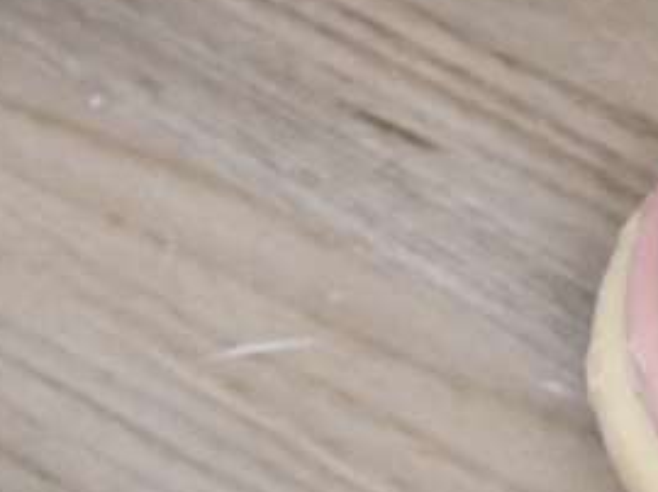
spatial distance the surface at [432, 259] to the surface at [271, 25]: 5 cm
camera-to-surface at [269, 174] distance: 53 cm
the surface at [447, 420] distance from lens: 50 cm
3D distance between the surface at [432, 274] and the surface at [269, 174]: 3 cm
